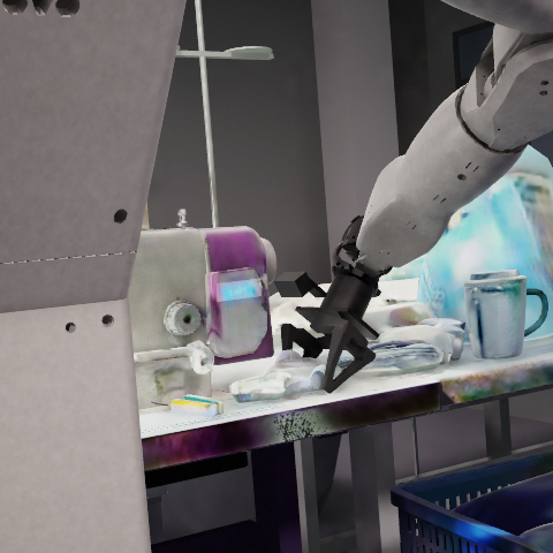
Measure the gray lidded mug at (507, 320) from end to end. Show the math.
Actual size: about 11.7 cm
Edges: (468, 324), (545, 317)
Size in the image = sqrt((545 - 468)^2 + (324 - 317)^2) = 77 px
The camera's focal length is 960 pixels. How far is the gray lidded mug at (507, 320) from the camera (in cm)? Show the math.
Distance from the camera = focal length * actual size / size in the image = 960 * 11.7 / 77 = 145.9 cm
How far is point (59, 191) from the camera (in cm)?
50.6
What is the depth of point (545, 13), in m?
0.84
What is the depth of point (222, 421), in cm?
107.4
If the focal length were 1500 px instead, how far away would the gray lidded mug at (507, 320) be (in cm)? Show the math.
Distance from the camera = focal length * actual size / size in the image = 1500 * 11.7 / 77 = 227.9 cm
